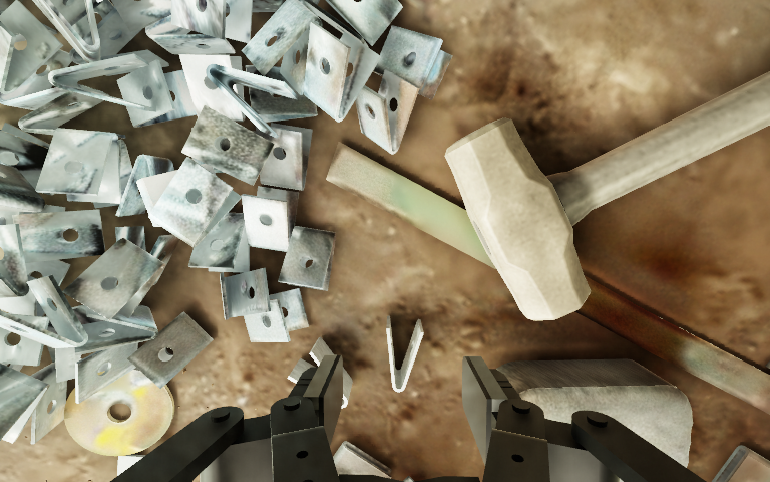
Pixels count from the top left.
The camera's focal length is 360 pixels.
Input: To grab the hammer at pixel [517, 235], do I steer left or right? Use a full sentence.
Output: To grasp the hammer at pixel [517, 235], the jaws have to slide right.
Input: To grab the open bracket at pixel [206, 141], do I steer left or right? Use a full sentence.
Output: To grasp the open bracket at pixel [206, 141], the jaws have to slide left.
Input: To grab the flat steel strip at pixel [603, 310], do I steer left or right? Use a full sentence.
Output: To grasp the flat steel strip at pixel [603, 310], the jaws have to slide right.
Input: To grab point [578, 290], do I steer left or right? Use a full sentence.
Output: To grasp point [578, 290], the jaws have to slide right.
Input: To grab point [273, 103], do I steer left or right? Use a full sentence.
Output: To grasp point [273, 103], the jaws have to slide left.
Input: To grab point [143, 210], do I steer left or right? Use a full sentence.
Output: To grasp point [143, 210], the jaws have to slide left.
